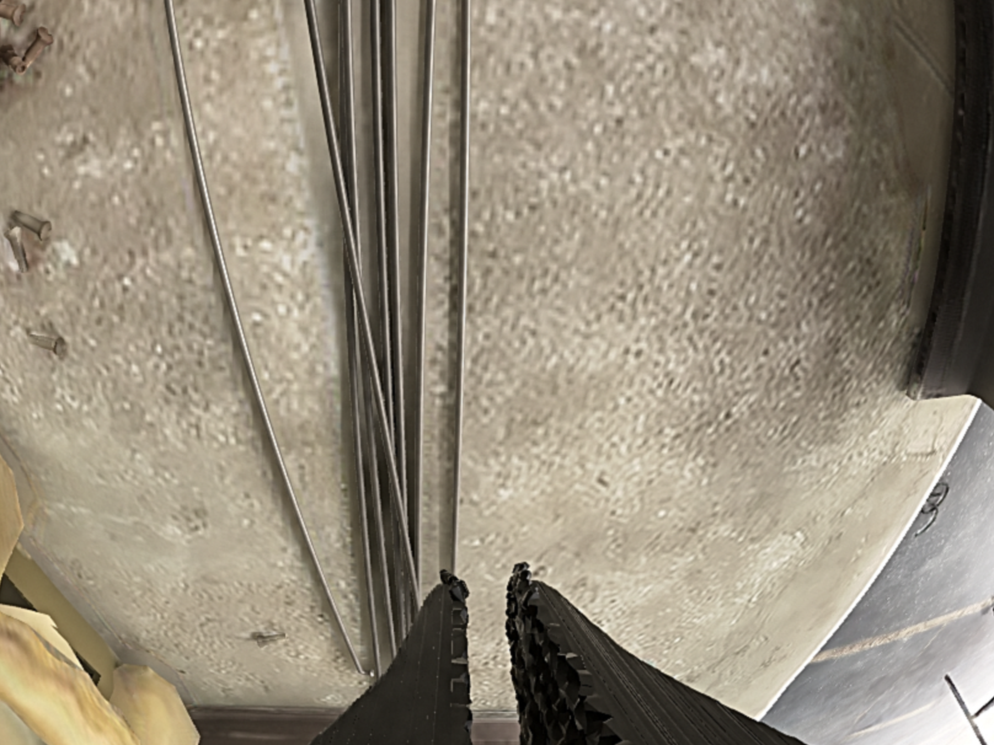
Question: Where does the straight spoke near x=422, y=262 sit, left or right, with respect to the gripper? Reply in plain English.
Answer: From the hand's current position, the straight spoke near x=422, y=262 is to the left.

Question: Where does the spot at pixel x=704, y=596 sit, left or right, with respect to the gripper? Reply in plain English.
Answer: From the hand's current position, the spot at pixel x=704, y=596 is to the right.

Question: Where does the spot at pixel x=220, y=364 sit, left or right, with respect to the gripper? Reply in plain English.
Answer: From the hand's current position, the spot at pixel x=220, y=364 is to the left.

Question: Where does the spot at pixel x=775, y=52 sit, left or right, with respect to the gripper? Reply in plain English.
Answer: From the hand's current position, the spot at pixel x=775, y=52 is to the right.

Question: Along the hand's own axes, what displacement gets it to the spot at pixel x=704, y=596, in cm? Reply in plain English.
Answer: The hand-frame displacement from the fingertips to the spot at pixel x=704, y=596 is 9.6 cm right, 8.3 cm down and 8.3 cm forward.

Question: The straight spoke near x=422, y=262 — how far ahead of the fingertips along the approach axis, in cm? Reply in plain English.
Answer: Moving straight along its axis, the tool tip reaches the level of the straight spoke near x=422, y=262 after 5.0 cm.

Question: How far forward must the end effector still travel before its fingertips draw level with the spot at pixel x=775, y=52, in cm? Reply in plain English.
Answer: Counting only the direction the gripper points, the spot at pixel x=775, y=52 is ahead of the jaw tips by 4.5 cm.

